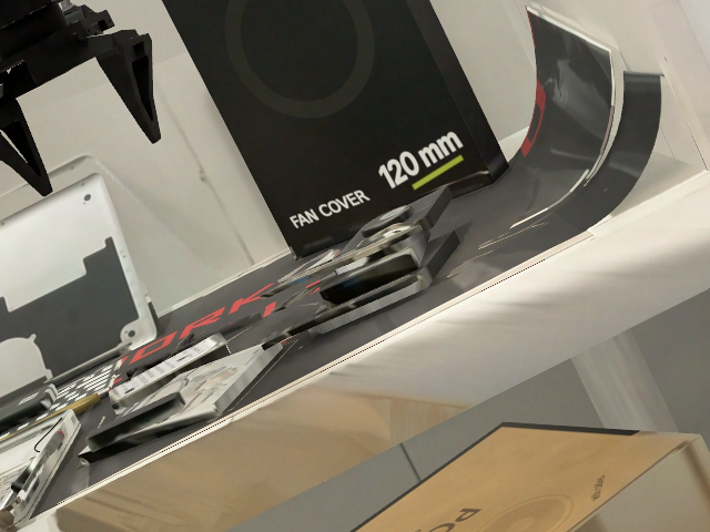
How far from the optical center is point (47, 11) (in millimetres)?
1118

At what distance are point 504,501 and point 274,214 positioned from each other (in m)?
0.535

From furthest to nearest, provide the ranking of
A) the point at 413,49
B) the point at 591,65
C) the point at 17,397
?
1. the point at 17,397
2. the point at 413,49
3. the point at 591,65

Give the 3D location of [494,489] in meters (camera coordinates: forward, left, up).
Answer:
(1.159, -0.103, -0.166)

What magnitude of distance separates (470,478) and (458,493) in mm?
23

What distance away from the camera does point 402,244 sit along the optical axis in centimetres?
123.5

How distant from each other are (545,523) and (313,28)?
608 millimetres

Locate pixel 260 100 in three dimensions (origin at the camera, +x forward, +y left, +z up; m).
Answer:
(1.533, 0.093, 0.163)

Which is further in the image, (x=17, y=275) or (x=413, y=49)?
(x=17, y=275)

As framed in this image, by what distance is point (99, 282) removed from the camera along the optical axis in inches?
63.57

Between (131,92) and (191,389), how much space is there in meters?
0.243

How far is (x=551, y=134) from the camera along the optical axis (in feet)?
4.676

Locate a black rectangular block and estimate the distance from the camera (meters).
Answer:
(354,278), 1.226 meters

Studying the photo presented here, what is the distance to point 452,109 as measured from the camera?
145.7 cm

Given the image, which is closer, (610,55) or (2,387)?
(610,55)

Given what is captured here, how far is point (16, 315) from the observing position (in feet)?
5.319

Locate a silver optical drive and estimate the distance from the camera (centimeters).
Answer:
(217, 394), 115.4 centimeters

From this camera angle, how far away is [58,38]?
110.1 centimetres

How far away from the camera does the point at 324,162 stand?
1.531 meters
